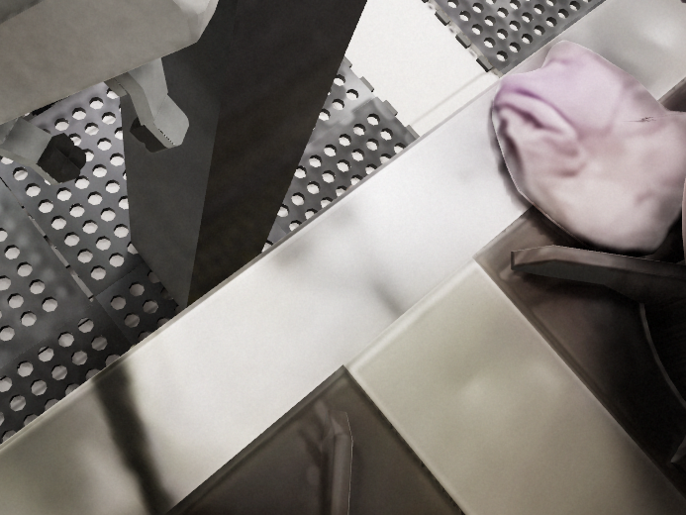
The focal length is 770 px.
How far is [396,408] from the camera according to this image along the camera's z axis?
1.273 ft

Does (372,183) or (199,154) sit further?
(199,154)

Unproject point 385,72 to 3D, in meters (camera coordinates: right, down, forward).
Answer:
(0.077, -0.335, 1.390)

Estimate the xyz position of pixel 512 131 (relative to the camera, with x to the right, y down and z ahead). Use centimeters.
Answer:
(9.4, -7.1, 43.4)

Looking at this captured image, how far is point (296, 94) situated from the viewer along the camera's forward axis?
0.656 meters

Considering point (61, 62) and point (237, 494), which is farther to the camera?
point (237, 494)

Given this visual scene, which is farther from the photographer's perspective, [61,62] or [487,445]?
[487,445]

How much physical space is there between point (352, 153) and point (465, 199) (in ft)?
2.965

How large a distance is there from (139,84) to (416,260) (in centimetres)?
18.3

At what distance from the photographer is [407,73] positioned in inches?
55.13

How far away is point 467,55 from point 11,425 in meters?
1.002

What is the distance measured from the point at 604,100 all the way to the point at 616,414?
0.173m

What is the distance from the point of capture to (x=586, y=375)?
0.418 m

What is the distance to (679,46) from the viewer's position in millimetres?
506

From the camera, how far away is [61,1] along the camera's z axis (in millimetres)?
257

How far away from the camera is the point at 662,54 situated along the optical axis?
50.1 centimetres

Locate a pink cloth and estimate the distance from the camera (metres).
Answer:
(604,139), 0.432 metres

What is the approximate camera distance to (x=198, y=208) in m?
0.762
